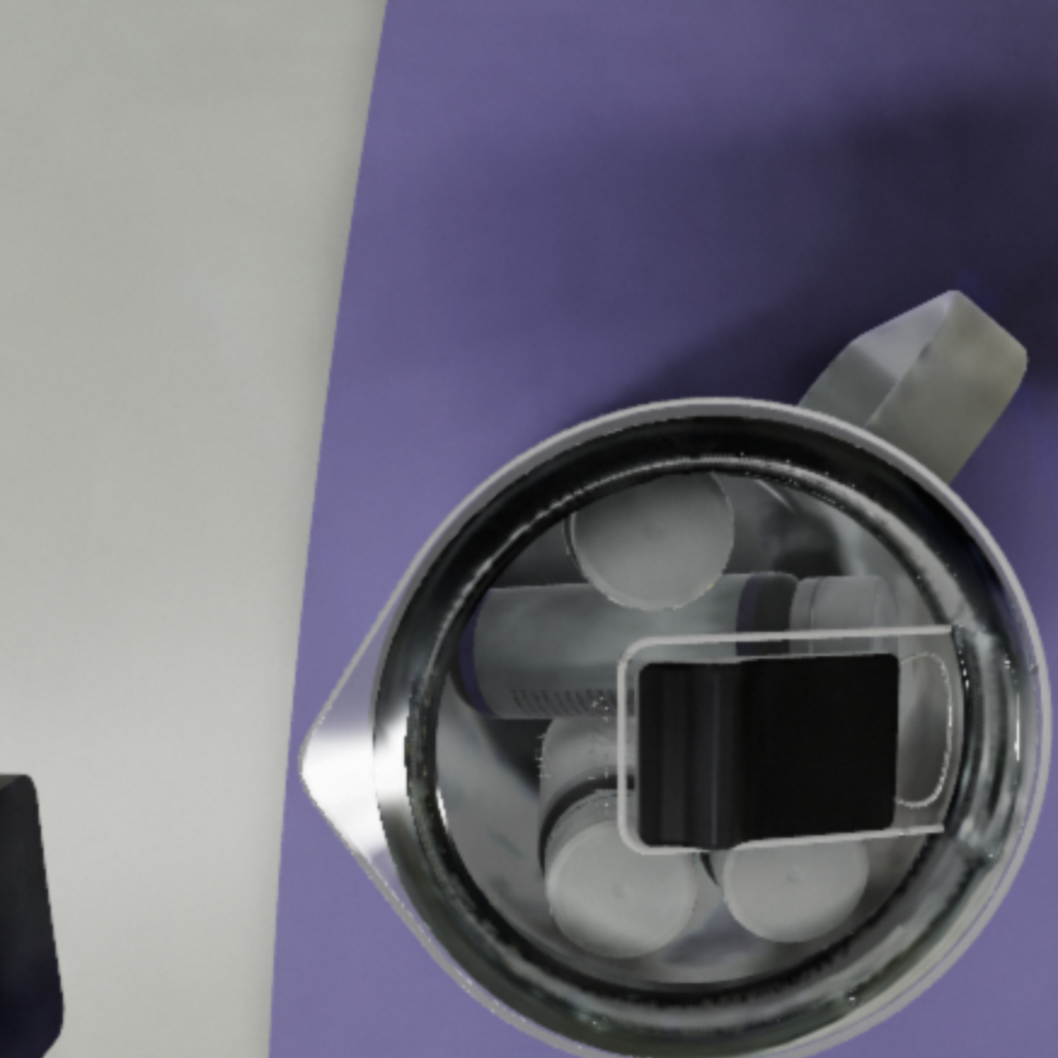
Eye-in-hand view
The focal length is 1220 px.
Input: Any idea how wide the cup lid at pixel <621, 671> is (inches)? Round it. Return JSON.
Output: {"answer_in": 3}
